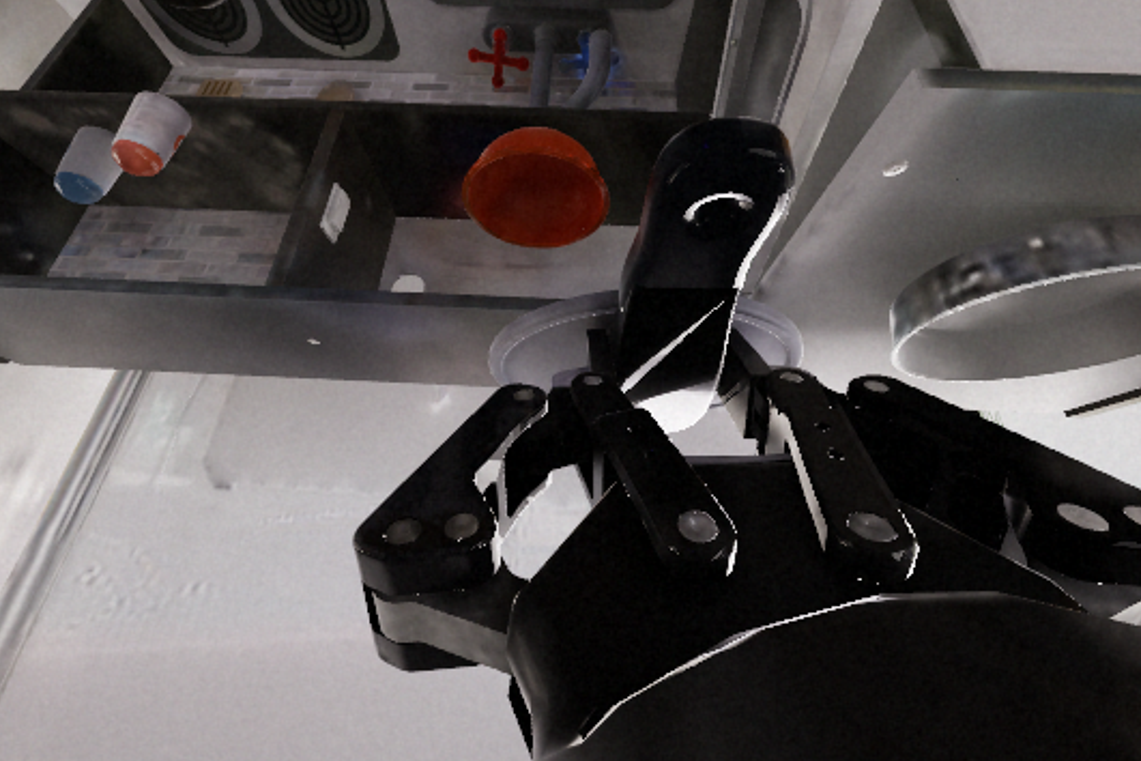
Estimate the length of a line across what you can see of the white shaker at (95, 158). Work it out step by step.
Actual span ~ 6.2 cm
Edge pixels: (73, 201), (109, 131)
Span in the image = sqrt((109 - 73)**2 + (201 - 131)**2) = 79 px
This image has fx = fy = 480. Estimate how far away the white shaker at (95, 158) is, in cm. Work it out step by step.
Distance from the camera = focal length * actual span / span in the image = 480 * 6.2 / 79 = 37.7 cm
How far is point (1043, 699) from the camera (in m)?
0.031
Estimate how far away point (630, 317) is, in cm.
13.7
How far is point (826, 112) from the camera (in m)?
0.167
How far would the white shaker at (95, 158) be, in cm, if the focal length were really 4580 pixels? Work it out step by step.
Distance from the camera = focal length * actual span / span in the image = 4580 * 6.2 / 79 = 359.4 cm
